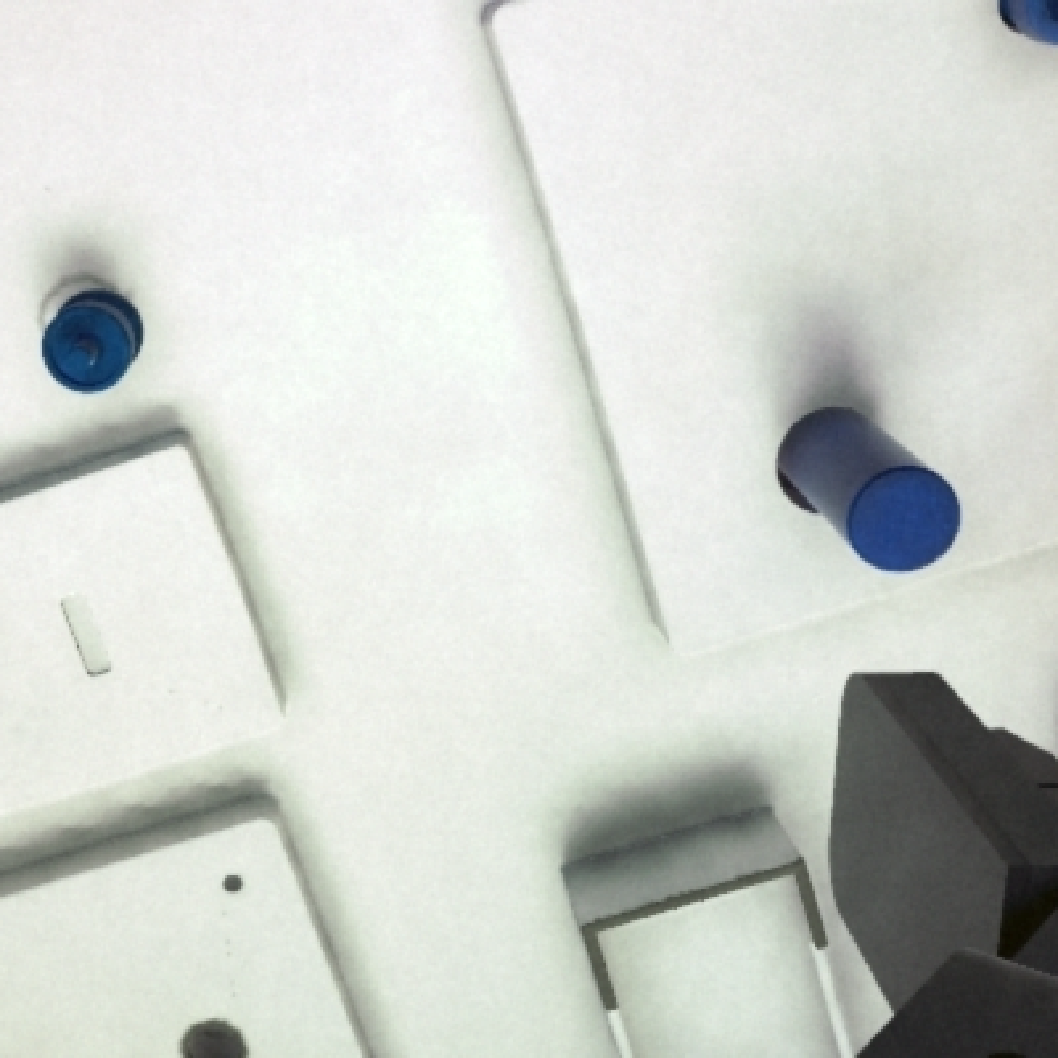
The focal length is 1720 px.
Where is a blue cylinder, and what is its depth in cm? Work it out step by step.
Location: (842, 453)
Edge pixels: (832, 526), (908, 449)
Apparent size = √((908 - 832)² + (526 - 449)²) = 108 px
Actual size ≈ 1.5 cm
Distance = focal length · actual size / apparent size = 1720 · 1.5 / 108 = 23.9 cm
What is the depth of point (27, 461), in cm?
27.9
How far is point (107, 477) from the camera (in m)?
0.271
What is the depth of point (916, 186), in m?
0.258
